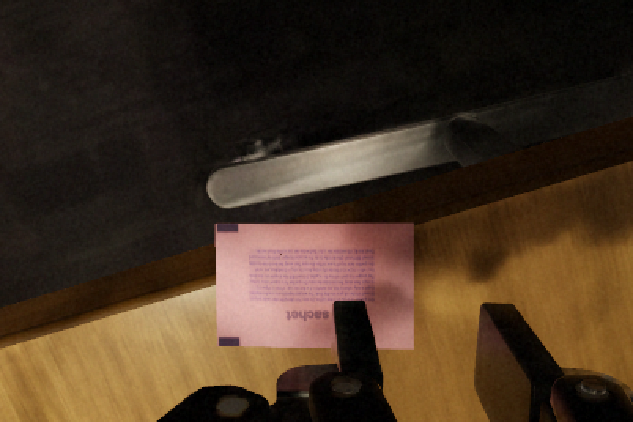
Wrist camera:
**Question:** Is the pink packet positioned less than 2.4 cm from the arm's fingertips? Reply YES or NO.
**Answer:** NO

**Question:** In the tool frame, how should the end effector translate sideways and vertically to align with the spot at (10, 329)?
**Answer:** left: 10.9 cm, then down: 1.8 cm

